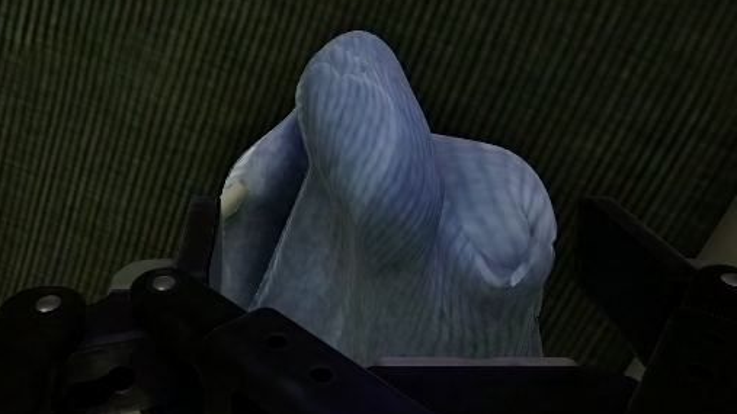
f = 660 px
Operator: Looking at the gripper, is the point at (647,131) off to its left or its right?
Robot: right
